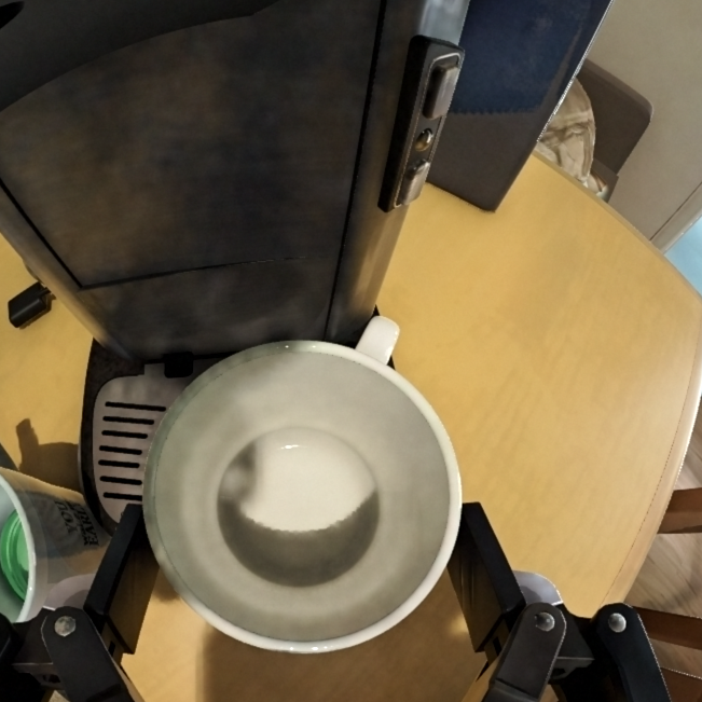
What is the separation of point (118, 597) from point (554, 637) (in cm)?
9.6

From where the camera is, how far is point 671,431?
0.803 ft

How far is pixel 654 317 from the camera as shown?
0.29m

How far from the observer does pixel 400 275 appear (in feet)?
0.87

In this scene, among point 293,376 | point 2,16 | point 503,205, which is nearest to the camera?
point 2,16

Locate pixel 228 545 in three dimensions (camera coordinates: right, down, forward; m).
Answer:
(-0.049, 0.081, 0.151)

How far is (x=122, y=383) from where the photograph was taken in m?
0.19

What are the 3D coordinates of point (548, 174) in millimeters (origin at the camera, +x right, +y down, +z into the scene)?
(193, -168, 340)

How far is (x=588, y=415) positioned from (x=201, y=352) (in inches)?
9.54

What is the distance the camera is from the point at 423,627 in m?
0.18

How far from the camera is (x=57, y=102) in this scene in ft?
0.21

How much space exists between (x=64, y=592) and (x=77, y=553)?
0.08 meters

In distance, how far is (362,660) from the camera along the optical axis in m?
0.17

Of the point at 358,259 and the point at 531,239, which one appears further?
the point at 531,239

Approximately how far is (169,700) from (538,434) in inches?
10.19

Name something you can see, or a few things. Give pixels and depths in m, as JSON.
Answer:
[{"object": "cup", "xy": [316, 536], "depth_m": 0.164}]

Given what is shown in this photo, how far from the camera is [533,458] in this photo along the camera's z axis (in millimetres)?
224

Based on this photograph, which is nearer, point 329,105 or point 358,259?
point 329,105
